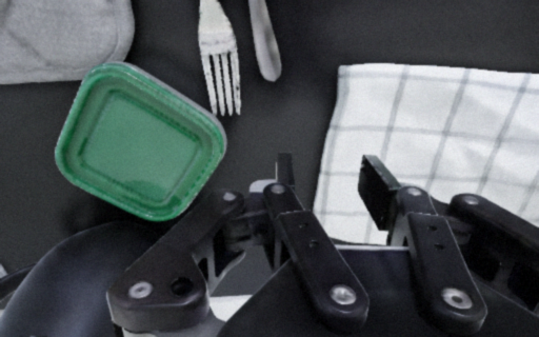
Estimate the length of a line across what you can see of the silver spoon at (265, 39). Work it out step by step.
Real span: about 1.2 cm
Endpoints: (254, 42), (274, 38)
Apparent span = sqrt((274 - 254)^2 + (42 - 38)^2) = 20 px
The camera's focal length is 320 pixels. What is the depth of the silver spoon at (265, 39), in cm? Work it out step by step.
Distance from the camera = focal length * real span / apparent span = 320 * 1.2 / 20 = 19.2 cm
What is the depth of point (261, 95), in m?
0.217
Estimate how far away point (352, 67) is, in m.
0.204
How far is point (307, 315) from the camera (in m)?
0.075
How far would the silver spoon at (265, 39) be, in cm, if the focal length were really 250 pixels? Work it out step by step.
Distance from the camera = focal length * real span / apparent span = 250 * 1.2 / 20 = 15.0 cm
